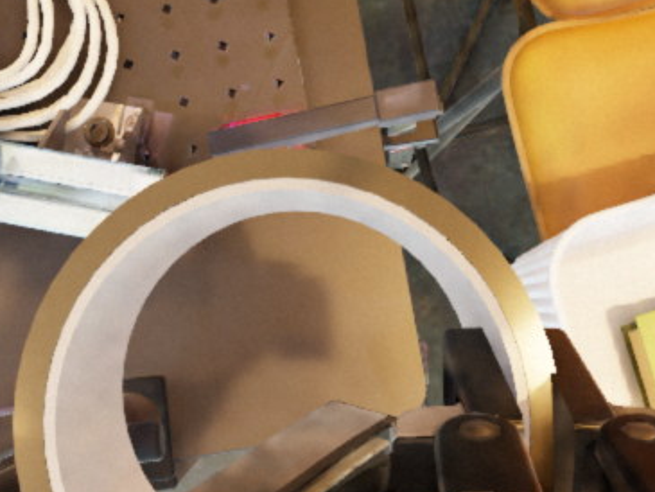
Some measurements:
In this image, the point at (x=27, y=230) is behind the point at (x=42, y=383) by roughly 32.8 centimeters.
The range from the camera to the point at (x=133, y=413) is 42.6 centimeters.
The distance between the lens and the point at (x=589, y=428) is 13.2 centimeters.
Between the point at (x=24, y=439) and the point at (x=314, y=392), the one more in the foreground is the point at (x=24, y=439).
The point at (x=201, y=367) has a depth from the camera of 47.2 centimeters.
